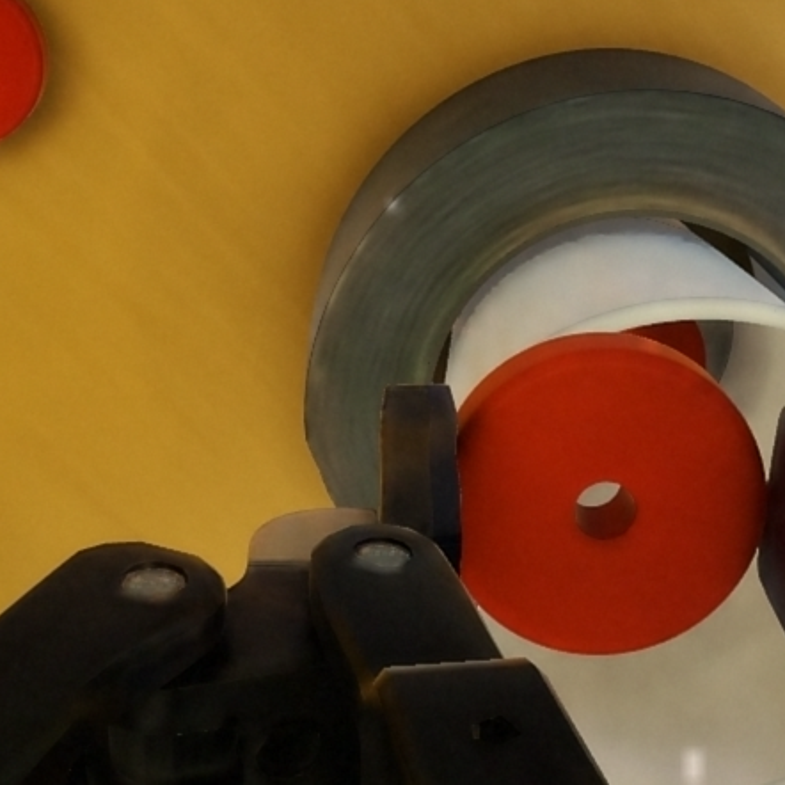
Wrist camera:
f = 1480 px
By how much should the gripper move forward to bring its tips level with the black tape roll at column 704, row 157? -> approx. 11.0 cm
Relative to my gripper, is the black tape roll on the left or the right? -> right
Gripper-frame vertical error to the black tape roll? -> up: 0.9 cm
